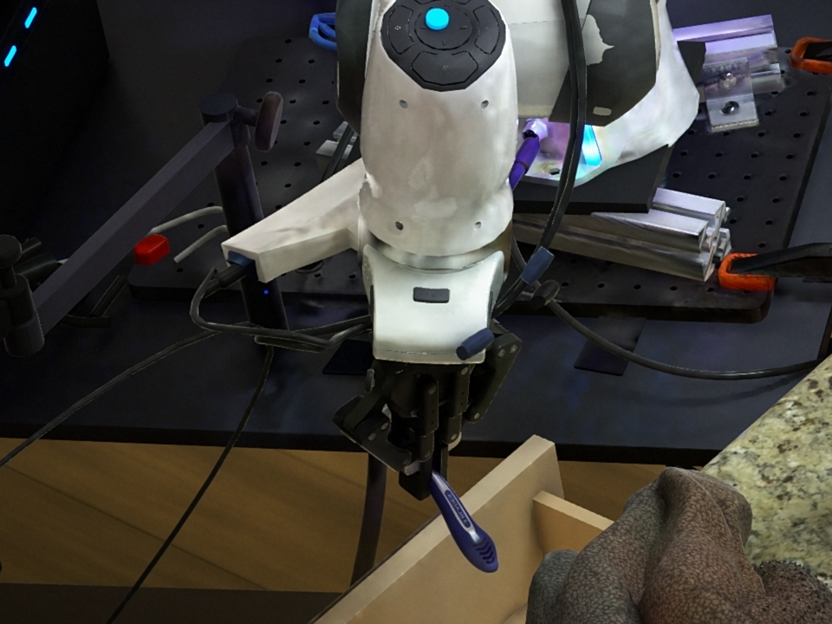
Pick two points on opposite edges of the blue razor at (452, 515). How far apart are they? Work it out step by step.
True size ≈ 6.4 cm
Edge pixels: (429, 485), (496, 570)
Size in pixels = √((496 − 429)² + (570 − 485)²) = 108 px
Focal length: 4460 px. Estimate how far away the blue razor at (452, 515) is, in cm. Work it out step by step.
Distance = focal length × true size / size in pixels = 4460 × 6.4 / 108 = 264.3 cm
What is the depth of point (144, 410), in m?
3.026
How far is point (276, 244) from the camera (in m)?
2.547
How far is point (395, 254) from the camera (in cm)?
249.2
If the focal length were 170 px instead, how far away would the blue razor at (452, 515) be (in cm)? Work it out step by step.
Distance = focal length × true size / size in pixels = 170 × 6.4 / 108 = 10.1 cm
